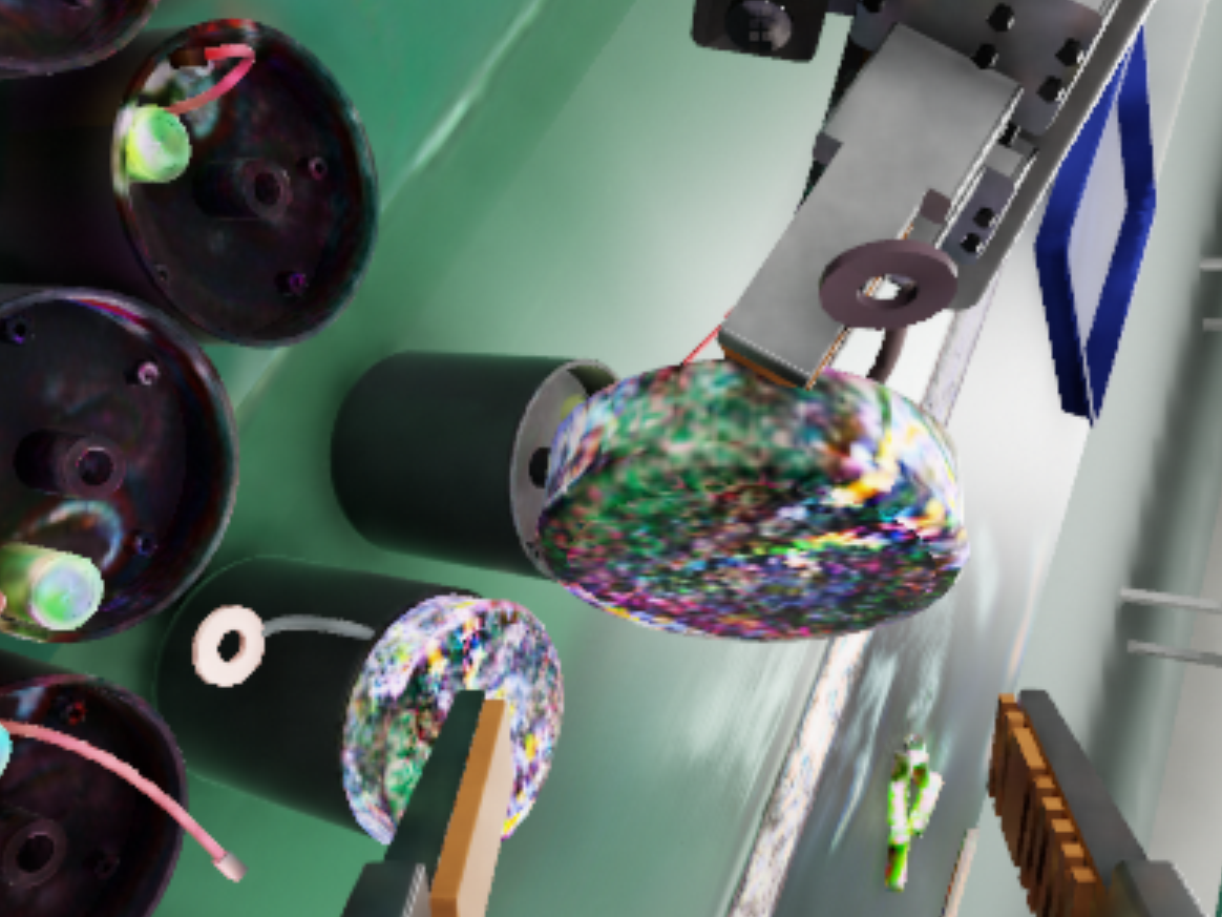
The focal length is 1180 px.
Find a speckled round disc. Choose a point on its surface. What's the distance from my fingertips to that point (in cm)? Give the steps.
Where the fingertips would meet: pixel (751, 740), depth ≈ 16.5 cm
Speckled round disc: pixel (848, 461), depth ≈ 17.4 cm
Ahead = object depth - fingertip depth = 17.4 - 16.5 = 0.9 cm
Right of the fingertips ≈ 1.5 cm
Down from the fingertips ≈ -3.9 cm
Straight-line distance = sqrt(ahead^2 + right^2 + down^2) = sqrt(0.9^2 + 1.5^2 + (-3.9)^2) = 4.3 cm
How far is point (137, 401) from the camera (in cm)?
27.5
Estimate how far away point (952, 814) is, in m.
1.147
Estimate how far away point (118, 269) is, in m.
0.260
